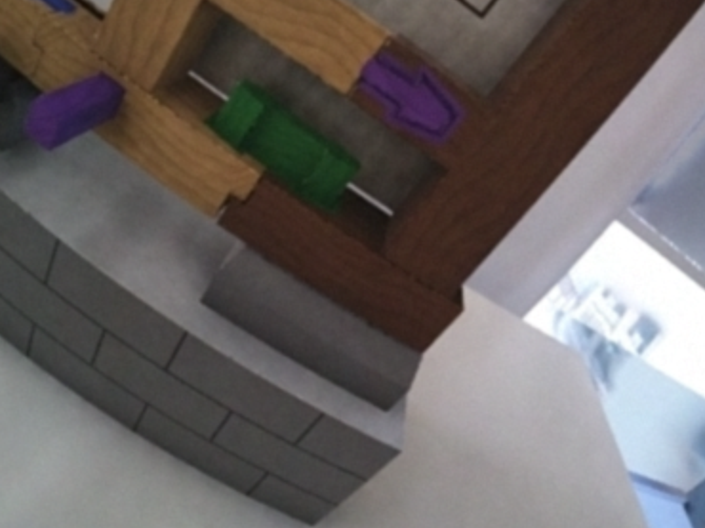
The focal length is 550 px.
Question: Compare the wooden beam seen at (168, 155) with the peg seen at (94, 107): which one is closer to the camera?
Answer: the peg

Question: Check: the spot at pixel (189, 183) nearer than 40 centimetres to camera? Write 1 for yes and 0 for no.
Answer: 1

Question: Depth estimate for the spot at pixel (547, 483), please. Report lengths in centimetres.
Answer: around 36.5 centimetres

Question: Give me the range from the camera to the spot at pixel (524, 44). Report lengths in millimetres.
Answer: around 180 millimetres

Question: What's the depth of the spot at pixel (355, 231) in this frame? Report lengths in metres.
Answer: around 0.193 metres

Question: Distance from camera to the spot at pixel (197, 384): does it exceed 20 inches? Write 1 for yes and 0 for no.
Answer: 0

